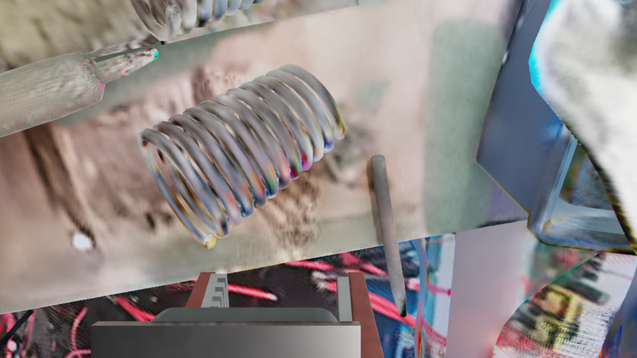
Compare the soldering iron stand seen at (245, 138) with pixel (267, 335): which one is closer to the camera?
pixel (267, 335)
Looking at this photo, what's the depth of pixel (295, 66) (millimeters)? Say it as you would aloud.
one hundred ninety-eight millimetres
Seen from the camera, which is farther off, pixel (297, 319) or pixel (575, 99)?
pixel (575, 99)
